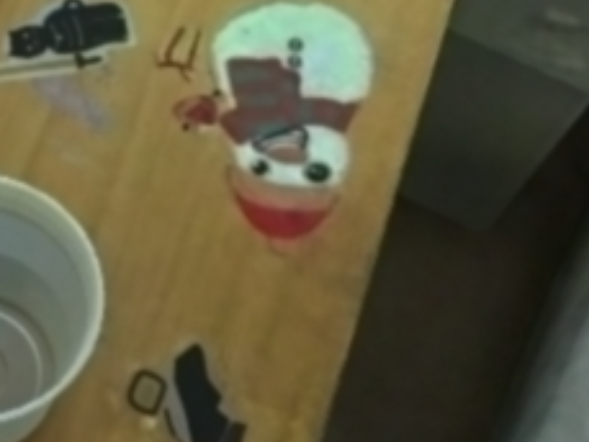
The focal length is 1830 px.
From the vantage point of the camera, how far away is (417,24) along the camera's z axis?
3.466 feet

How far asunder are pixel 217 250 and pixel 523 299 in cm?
107.4

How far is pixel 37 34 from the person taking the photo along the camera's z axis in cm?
101.5

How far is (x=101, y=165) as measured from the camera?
99.5 cm

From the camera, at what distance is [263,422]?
963 millimetres

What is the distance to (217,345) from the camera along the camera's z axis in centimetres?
97.3

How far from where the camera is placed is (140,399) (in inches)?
37.63

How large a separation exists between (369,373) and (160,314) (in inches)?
39.73

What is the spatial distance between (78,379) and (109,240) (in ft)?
0.26

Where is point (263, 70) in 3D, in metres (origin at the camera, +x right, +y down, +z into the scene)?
(-0.017, -0.085, 1.030)

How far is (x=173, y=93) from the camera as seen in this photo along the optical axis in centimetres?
101.7

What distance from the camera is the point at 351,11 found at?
1.05m

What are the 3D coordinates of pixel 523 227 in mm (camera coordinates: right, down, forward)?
(255, 7, 2050)

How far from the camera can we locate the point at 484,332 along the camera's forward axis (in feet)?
6.57

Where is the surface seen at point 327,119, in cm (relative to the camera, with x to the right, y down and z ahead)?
(1.9, -5.7, 102.7)
